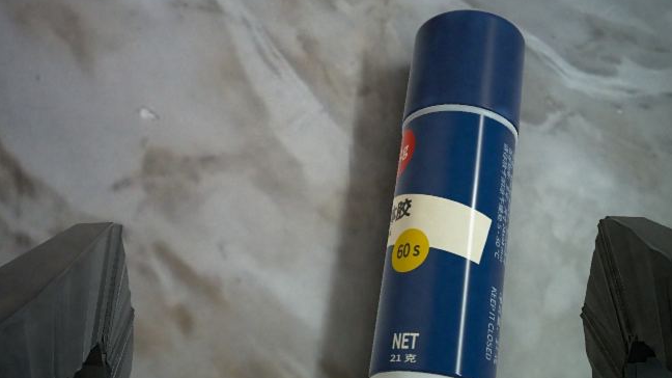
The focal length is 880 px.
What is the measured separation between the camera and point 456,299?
0.17 m

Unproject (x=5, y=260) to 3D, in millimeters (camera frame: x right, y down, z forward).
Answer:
(-68, 15, 181)

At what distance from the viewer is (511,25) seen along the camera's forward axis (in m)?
0.20

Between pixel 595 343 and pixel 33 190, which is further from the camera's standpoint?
pixel 33 190

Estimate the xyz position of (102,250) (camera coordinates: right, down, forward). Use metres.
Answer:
(-0.021, 0.005, 0.078)

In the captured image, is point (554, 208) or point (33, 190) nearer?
point (33, 190)

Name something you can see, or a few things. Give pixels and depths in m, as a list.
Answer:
- dark blue glue stick cap (477, 63): 0.193 m

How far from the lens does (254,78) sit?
209mm

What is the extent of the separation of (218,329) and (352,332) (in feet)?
0.10

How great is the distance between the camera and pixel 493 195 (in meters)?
0.18

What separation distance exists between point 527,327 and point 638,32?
91 mm

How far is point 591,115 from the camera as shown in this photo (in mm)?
226

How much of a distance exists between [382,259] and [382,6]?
0.07 metres

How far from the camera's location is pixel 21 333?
55 millimetres

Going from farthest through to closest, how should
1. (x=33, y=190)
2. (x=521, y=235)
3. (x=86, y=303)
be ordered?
(x=521, y=235) > (x=33, y=190) > (x=86, y=303)

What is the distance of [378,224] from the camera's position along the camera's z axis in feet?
0.66

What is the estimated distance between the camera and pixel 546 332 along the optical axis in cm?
20.1
